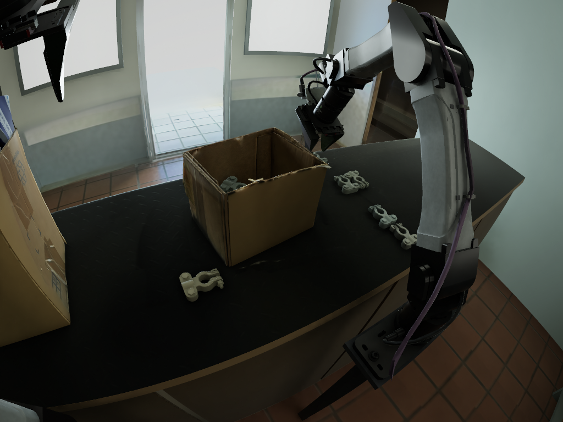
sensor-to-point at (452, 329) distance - 53.5 in.
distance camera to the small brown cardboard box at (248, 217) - 15.2 in.
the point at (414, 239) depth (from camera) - 19.2 in.
